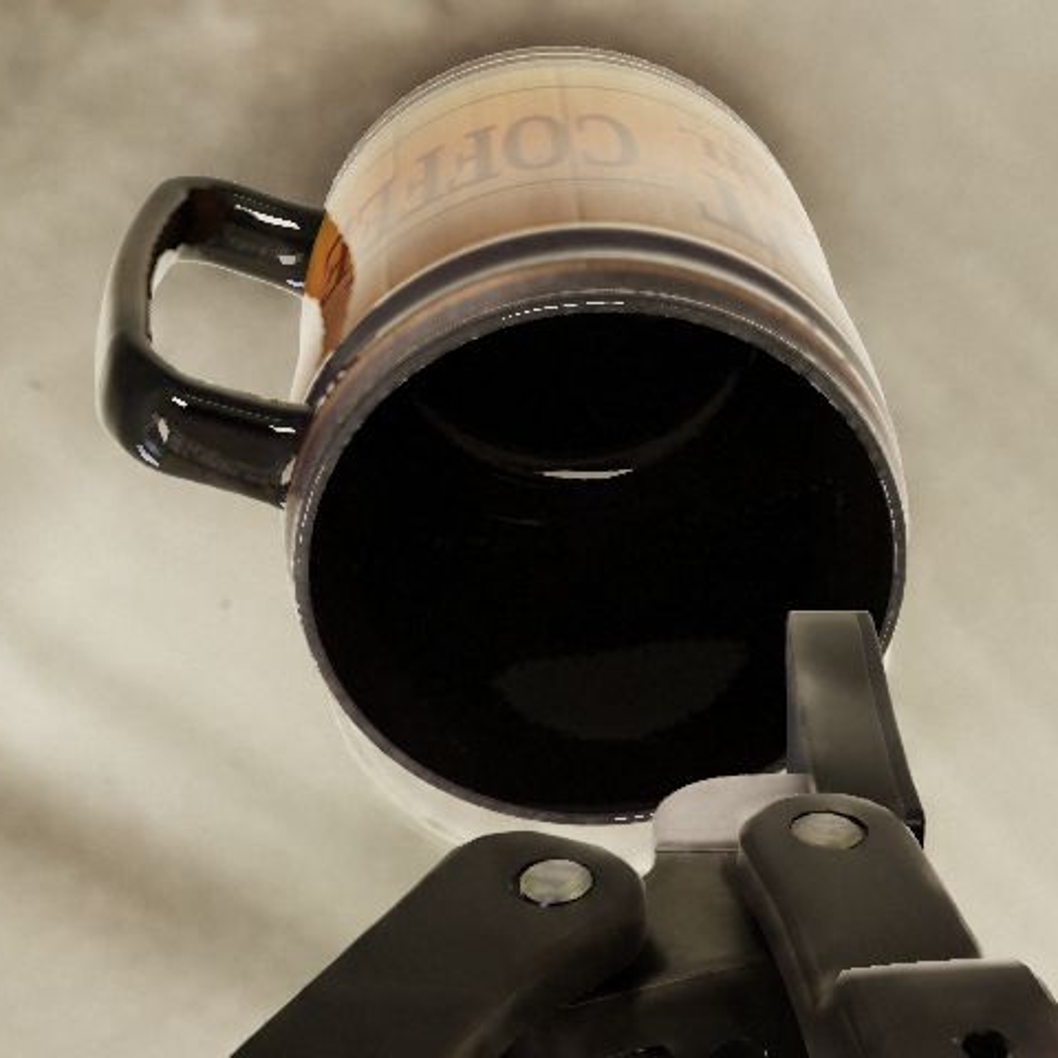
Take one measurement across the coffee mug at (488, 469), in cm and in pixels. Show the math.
True size ≈ 8.3 cm
Edge pixels: (284, 549), (854, 327)
Apparent size = √((854 - 284)² + (549 - 327)²) = 612 px
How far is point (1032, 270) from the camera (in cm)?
35.9
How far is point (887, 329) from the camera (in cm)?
36.3
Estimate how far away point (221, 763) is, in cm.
39.8
